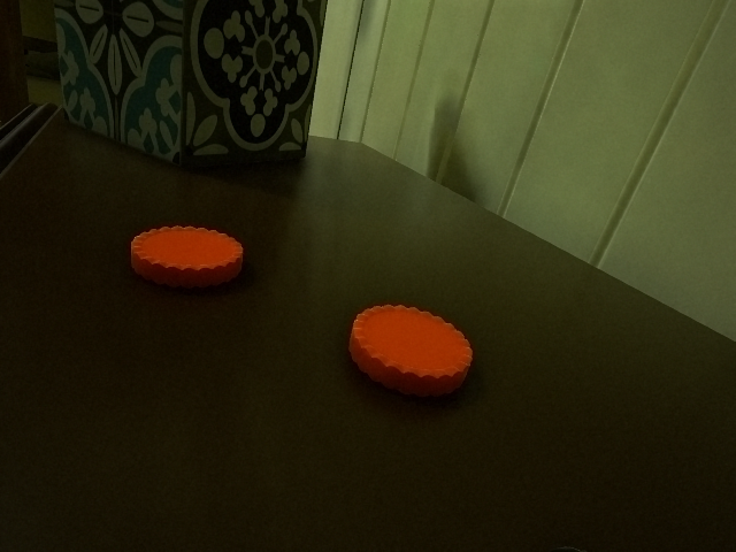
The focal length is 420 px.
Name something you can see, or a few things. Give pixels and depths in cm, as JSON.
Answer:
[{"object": "scalloped token", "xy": [185, 268], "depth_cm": 11.9}, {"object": "scalloped disc", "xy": [419, 349], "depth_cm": 10.8}]

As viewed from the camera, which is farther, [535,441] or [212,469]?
[535,441]

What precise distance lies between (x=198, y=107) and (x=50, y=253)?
12.8cm

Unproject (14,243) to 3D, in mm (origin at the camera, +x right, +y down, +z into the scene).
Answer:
(-104, -10, 126)

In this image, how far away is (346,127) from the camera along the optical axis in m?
0.54

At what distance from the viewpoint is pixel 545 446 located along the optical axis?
9.5 centimetres

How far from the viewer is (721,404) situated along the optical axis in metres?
0.13

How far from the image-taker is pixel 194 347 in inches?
3.95

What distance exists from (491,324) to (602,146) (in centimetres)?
16.9

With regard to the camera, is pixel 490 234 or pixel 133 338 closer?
pixel 133 338

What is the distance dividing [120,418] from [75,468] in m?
0.01

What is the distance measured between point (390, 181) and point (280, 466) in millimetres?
262

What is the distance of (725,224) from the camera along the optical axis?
0.20 metres

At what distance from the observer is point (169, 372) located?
0.09 m

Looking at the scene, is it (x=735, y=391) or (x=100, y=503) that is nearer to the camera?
(x=100, y=503)

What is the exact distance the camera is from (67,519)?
0.06 m

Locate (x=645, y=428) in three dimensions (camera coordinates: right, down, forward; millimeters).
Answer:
(71, 39, 109)

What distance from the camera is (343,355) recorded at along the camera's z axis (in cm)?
11.0
